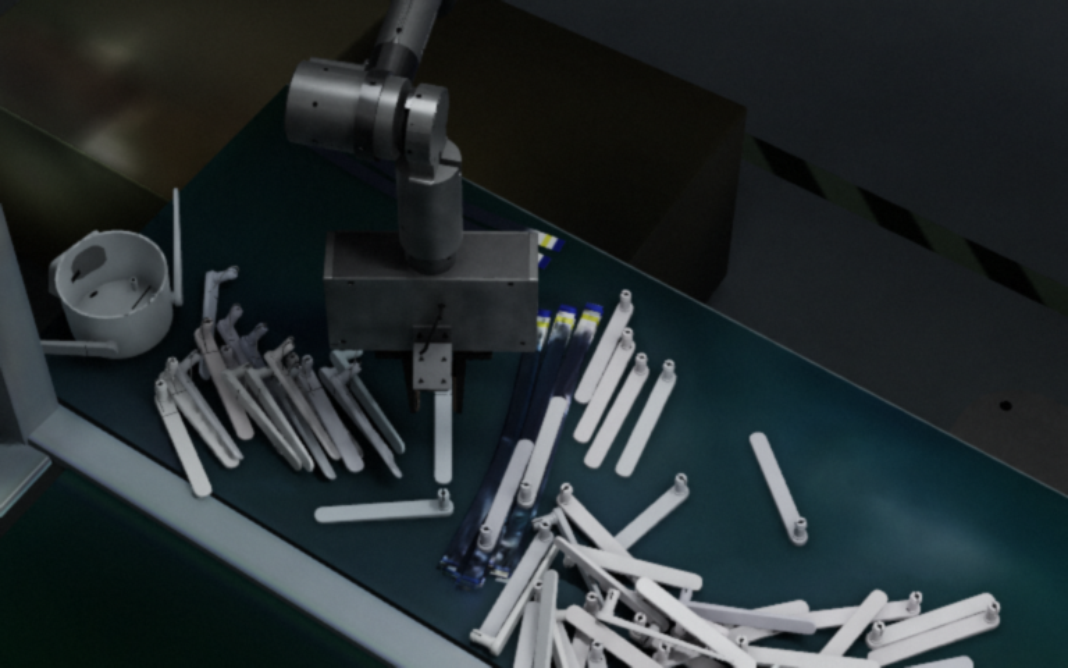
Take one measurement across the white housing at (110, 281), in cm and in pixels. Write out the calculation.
True size ≈ 10.4 cm
Edge pixels: (86, 236), (148, 350)
Size in the image = sqrt((148 - 86)^2 + (350 - 236)^2) = 130 px
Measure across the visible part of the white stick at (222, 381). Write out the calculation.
True size ≈ 10.0 cm
Edge pixels: (201, 324), (244, 439)
Size in the image = sqrt((244 - 201)^2 + (439 - 324)^2) = 123 px
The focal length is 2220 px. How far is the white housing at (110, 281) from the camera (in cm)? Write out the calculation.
Depth = focal length * true size / size in the image = 2220 * 10.4 / 130 = 177.6 cm
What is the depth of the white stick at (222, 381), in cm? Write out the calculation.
Depth = focal length * true size / size in the image = 2220 * 10.0 / 123 = 180.5 cm
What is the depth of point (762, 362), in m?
1.774
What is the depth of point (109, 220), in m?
2.487
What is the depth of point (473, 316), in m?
1.560
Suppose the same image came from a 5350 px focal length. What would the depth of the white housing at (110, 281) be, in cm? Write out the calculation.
Depth = focal length * true size / size in the image = 5350 * 10.4 / 130 = 428.0 cm
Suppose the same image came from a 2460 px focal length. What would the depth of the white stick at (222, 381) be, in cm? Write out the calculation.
Depth = focal length * true size / size in the image = 2460 * 10.0 / 123 = 200.0 cm
